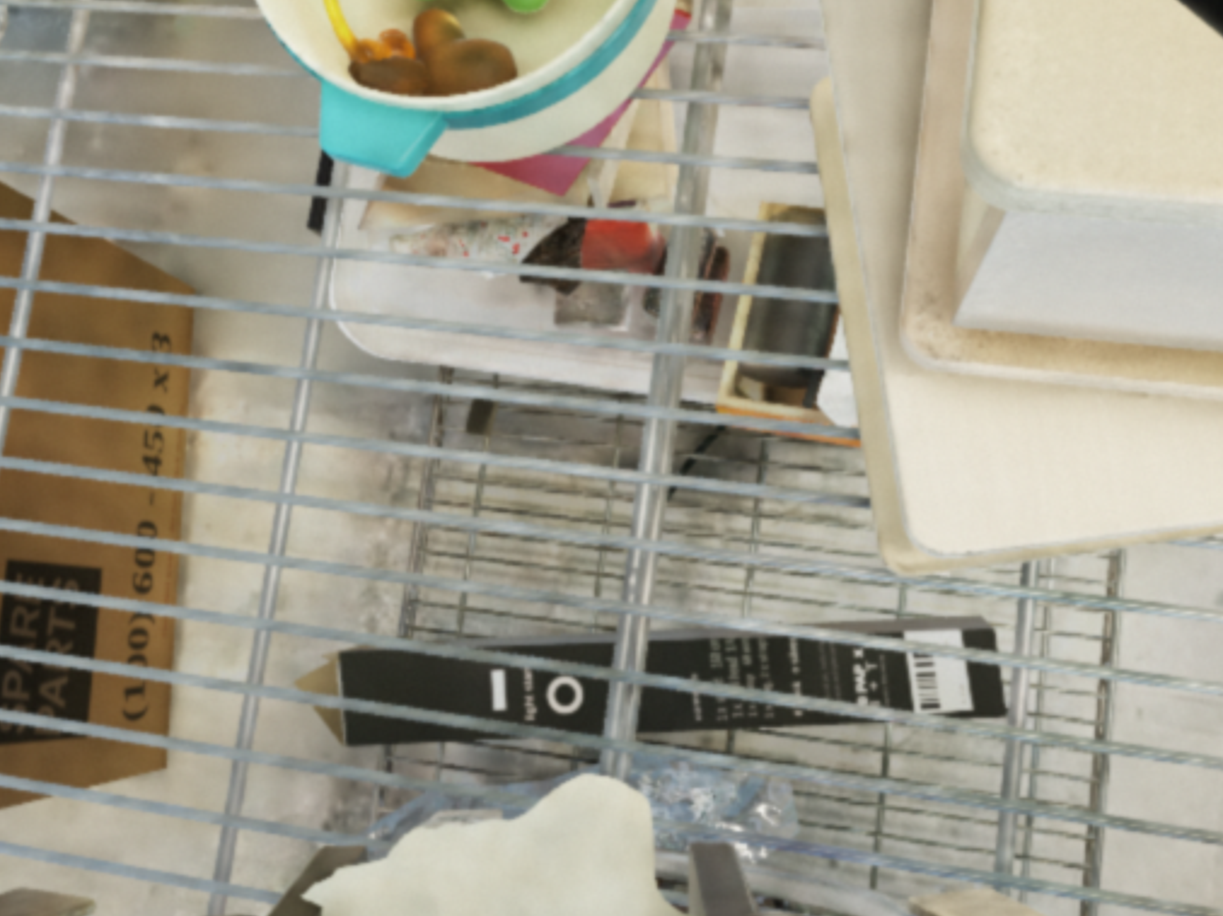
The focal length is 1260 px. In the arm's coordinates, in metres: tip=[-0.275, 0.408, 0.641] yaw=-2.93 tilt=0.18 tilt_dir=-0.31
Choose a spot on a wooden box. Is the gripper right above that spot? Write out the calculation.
Wooden box: pixel (1110, 487)
Where the gripper would land: (755, 687)
Gap right in the image ≈ 0.099 m
Gap up in the image ≈ 0.068 m
Image right, in the arm's axes = (cos(yaw), sin(yaw)) = (cos(-2.93), sin(-2.93)) = (-0.978, -0.210)
Image up, in the arm's axes = (-sin(yaw), cos(yaw)) = (0.210, -0.978)
Move = gap right × image right + gap up × image up = 0.099 × (-0.978, -0.210) + 0.068 × (0.210, -0.978) = (-0.083, -0.087) m
Target = tip + move = (-0.275, 0.408) + (-0.083, -0.087) = (-0.358, 0.321) m
Length of the move = √((-0.083)² + (-0.087)²) = 0.120 m
Lined up (within 0.02 m)? 0.120 ≥ 0.02, so no
